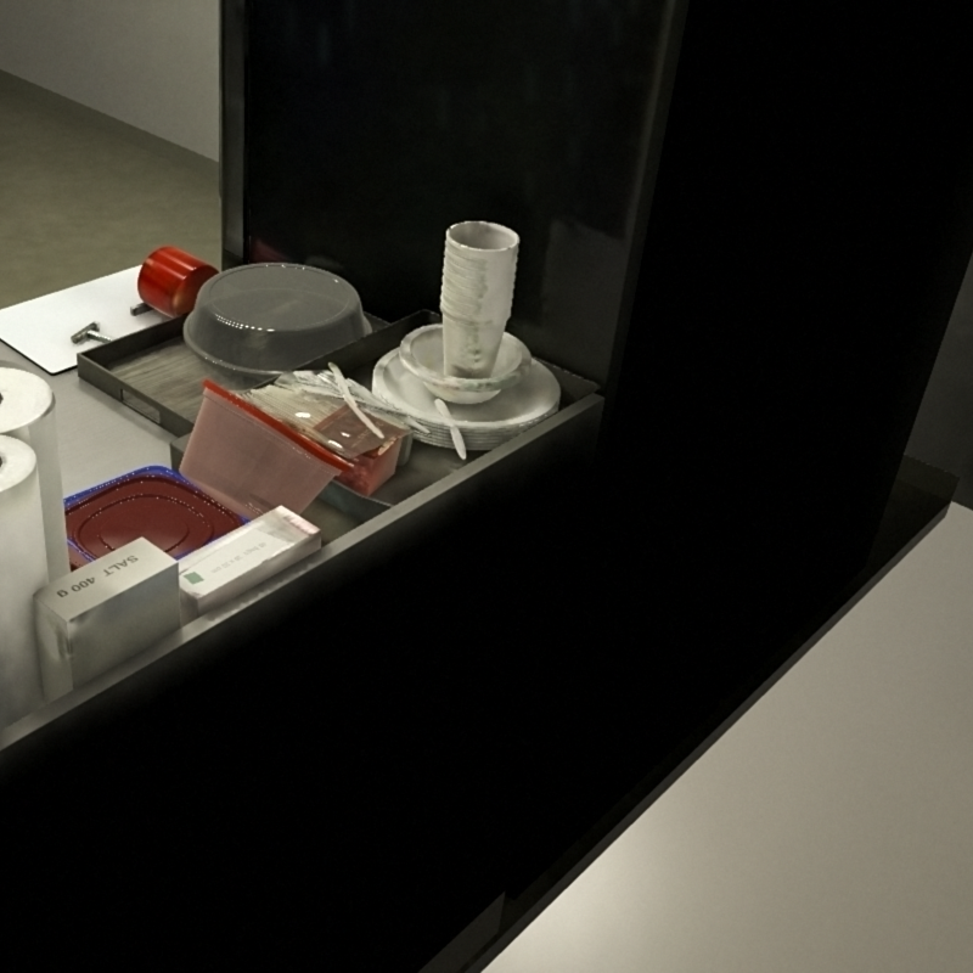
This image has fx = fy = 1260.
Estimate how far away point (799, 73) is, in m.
1.588
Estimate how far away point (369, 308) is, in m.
1.794
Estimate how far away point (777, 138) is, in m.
1.620
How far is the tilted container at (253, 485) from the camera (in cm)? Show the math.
True span ≈ 14.2 cm
Edges: (192, 431), (308, 504)
Span in the image = sqrt((308 - 192)^2 + (504 - 431)^2) = 137 px
Distance = focal length * true span / span in the image = 1260 * 14.2 / 137 = 130.6 cm
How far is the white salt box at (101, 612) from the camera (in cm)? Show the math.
True span ≈ 13.2 cm
Edges: (38, 649), (178, 569)
Span in the image = sqrt((178 - 38)^2 + (649 - 569)^2) = 161 px
Distance = focal length * true span / span in the image = 1260 * 13.2 / 161 = 103.3 cm
